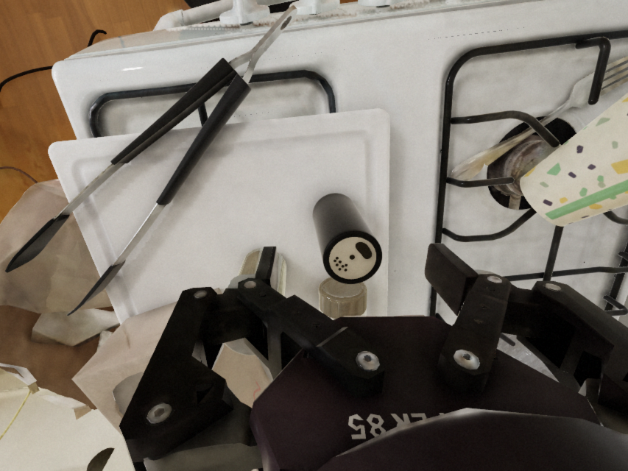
For this image, is the fork at (470, 170) less than 0.2 metres away from the camera?
no

How much distance separates the camera from the patterned paper cup at (582, 185)? Measure in meters.
0.241 metres

Along the viewing direction, how far away is the spot at pixel (267, 110)? Measure in meters.
0.287 metres

Is the black cylinder jar at (338, 218) less than 0.13 metres out from the lens?
no

Find the depth of the stove grate at (584, 40). Measure in meters.
0.257 metres

What's the spatial distance between the black cylinder jar at (338, 218) and the spot at pixel (345, 188)? Measure in meters.
0.067 metres

how far is it the patterned paper cup at (582, 185) to the fork at (470, 170)
Measure in meters.
0.098 metres

What distance separates the stove grate at (584, 40) from the spot at pixel (264, 329)? Measure in meters.
0.358 metres

